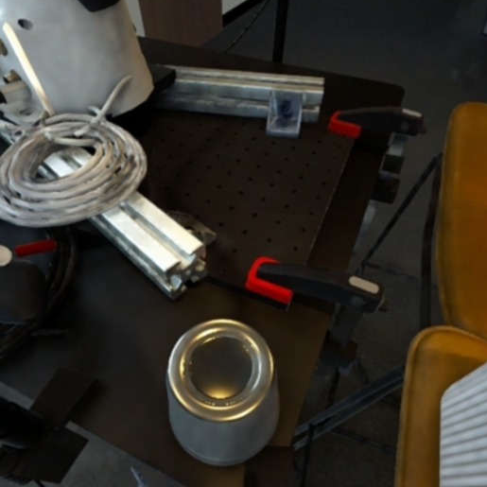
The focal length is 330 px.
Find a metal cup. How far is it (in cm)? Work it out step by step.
Position in the image: (234, 411)
Endpoints: (168, 396), (277, 387)
Span in pixels = sqrt((277 - 168)^2 + (396 - 387)^2) = 109 px
Real span: about 5.7 cm
Distance = focal length * real span / span in pixels = 330 * 5.7 / 109 = 17.3 cm
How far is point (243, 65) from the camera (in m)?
0.557
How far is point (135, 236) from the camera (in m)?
0.258
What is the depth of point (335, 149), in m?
0.398
